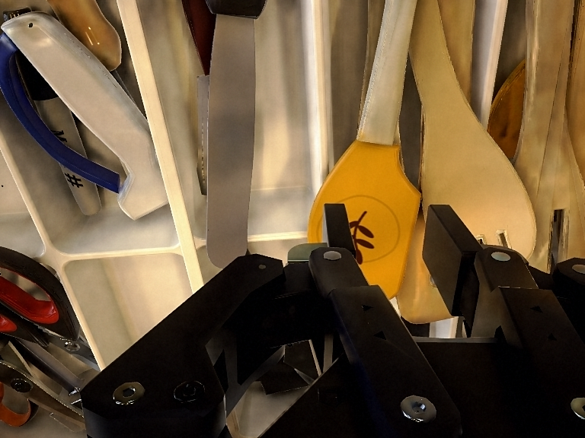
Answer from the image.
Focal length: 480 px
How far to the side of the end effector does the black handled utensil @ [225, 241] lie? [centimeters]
left 7.6
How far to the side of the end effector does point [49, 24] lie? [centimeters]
left 15.7
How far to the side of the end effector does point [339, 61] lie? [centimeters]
left 0.4
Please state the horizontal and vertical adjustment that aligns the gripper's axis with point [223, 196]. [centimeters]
left 7.5, down 3.5
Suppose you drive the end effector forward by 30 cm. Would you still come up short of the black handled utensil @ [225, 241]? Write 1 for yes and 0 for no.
0
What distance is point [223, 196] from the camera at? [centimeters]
29.8
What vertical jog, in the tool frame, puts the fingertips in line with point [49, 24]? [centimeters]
up 6.4
